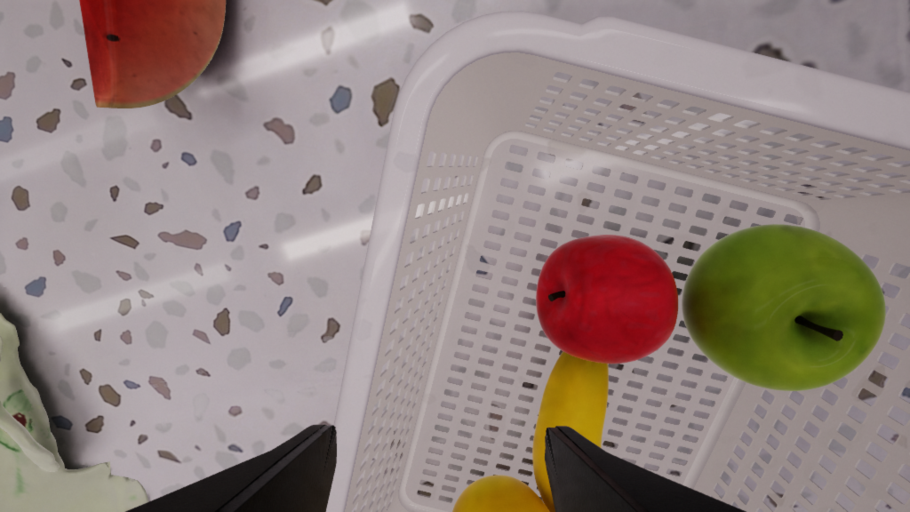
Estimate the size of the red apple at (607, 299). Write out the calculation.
Real size ≈ 6.8 cm
Opposite edges: (536, 299), (678, 299)
Size in the image = 678 − 536 = 142 px
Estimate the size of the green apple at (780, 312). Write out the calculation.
Real size ≈ 7.6 cm
Opposite edges: (746, 382), (820, 232)
Size in the image = √((820 − 746)² + (382 − 232)²) = 167 px
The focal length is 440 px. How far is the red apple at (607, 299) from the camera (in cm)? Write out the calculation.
Distance = focal length × real size / size in the image = 440 × 6.8 / 142 = 21.1 cm
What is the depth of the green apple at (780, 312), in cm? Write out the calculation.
Distance = focal length × real size / size in the image = 440 × 7.6 / 167 = 20.0 cm
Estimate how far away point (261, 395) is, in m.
0.312
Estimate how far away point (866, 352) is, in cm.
19.3
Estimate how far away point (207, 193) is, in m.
0.273
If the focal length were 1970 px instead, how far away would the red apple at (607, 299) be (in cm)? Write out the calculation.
Distance = focal length × real size / size in the image = 1970 × 6.8 / 142 = 94.3 cm
